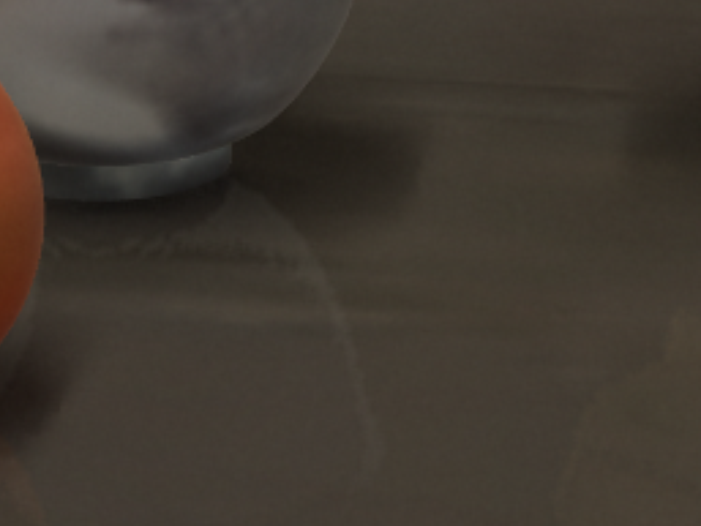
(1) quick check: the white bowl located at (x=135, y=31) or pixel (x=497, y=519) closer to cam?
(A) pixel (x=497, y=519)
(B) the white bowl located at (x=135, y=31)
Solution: A
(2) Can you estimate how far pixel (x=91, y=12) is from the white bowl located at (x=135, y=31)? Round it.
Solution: 0.01 meters.
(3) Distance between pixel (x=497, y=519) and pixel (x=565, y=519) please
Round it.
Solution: 0.01 meters.
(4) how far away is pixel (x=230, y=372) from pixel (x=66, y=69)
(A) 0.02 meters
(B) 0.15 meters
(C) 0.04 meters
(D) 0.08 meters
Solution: D
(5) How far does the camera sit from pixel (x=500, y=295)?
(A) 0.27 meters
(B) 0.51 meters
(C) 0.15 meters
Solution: B
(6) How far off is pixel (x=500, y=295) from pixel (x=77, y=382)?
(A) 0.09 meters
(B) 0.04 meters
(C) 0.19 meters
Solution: A
